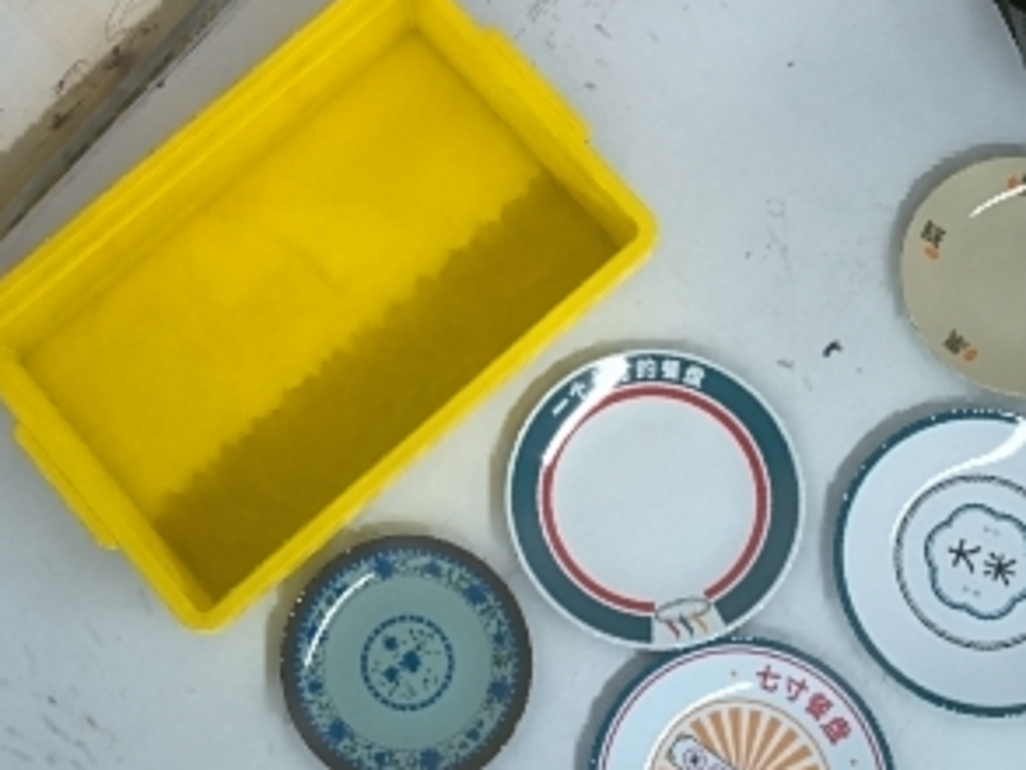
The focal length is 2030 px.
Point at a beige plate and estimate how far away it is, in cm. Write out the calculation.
Position in the image: (1024, 292)
Endpoints: (1024, 157), (1024, 394)
Size in the image = 394 - 157 = 237 px
Actual size ≈ 15.1 cm
Depth = focal length * actual size / size in the image = 2030 * 15.1 / 237 = 129.3 cm
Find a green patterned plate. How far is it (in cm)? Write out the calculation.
Position in the image: (376, 684)
Endpoints: (280, 663), (531, 663)
Size in the image = 531 - 280 = 251 px
Actual size ≈ 15.3 cm
Depth = focal length * actual size / size in the image = 2030 * 15.3 / 251 = 123.7 cm
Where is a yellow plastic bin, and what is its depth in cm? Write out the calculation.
Position in the image: (330, 169)
Endpoints: (63, 497), (542, 78)
Size in the image = sqrt((542 - 63)^2 + (497 - 78)^2) = 636 px
Actual size ≈ 37.8 cm
Depth = focal length * actual size / size in the image = 2030 * 37.8 / 636 = 120.7 cm
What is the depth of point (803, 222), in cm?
130.9
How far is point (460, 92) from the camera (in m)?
1.342
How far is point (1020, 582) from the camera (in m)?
1.237
